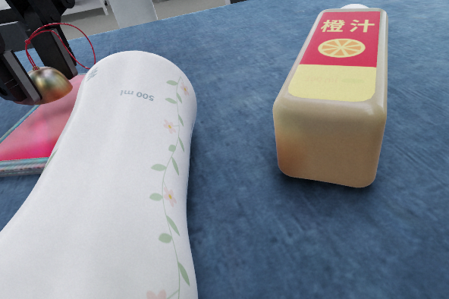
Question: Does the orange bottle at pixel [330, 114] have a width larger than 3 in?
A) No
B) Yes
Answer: A)

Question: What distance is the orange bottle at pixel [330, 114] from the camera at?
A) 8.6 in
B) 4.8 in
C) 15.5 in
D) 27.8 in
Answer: B)

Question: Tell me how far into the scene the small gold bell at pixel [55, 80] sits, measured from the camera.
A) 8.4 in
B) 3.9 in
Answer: A)

